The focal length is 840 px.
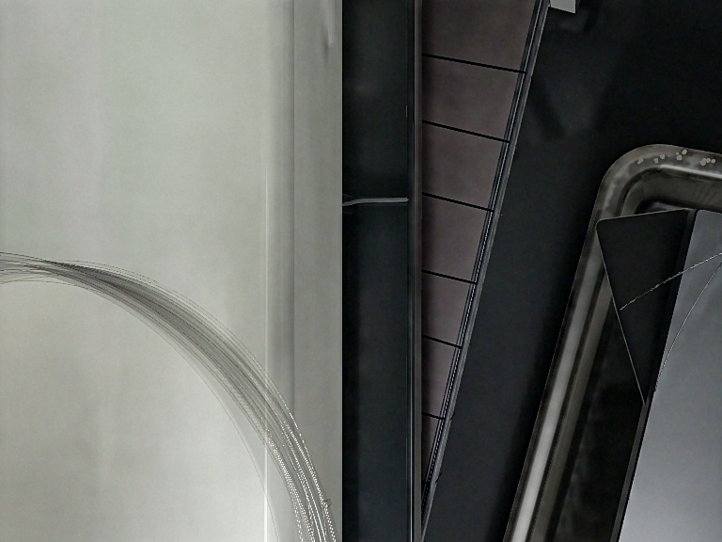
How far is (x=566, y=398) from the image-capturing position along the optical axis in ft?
1.031

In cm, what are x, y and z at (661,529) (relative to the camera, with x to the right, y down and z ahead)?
(7.1, 6.1, 19.7)

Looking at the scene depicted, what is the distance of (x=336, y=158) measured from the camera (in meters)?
0.156

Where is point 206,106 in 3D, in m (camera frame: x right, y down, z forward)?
(-0.024, -0.026, 0.131)

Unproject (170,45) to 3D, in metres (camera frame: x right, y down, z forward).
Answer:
(-0.030, -0.036, 0.133)

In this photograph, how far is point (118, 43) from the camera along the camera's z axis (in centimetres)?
13.5

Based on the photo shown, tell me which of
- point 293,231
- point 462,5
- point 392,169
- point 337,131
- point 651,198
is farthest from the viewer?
point 651,198

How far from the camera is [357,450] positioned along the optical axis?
0.181 meters

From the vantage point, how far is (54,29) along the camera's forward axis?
0.448 feet

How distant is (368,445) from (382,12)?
0.093m

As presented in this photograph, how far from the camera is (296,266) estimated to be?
0.439 feet

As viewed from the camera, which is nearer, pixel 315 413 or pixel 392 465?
pixel 315 413

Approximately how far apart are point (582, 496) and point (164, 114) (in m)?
0.272

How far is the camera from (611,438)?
342mm

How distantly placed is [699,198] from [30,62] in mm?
264

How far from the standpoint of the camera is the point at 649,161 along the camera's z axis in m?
0.306

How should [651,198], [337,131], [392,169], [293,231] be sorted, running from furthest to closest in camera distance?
[651,198], [392,169], [337,131], [293,231]

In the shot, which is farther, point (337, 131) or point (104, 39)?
point (337, 131)

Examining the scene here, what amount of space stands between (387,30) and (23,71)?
0.247ft

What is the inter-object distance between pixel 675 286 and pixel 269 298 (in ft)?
0.367

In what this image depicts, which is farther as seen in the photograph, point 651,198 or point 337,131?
point 651,198

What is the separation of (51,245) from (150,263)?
18mm

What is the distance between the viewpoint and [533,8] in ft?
0.637
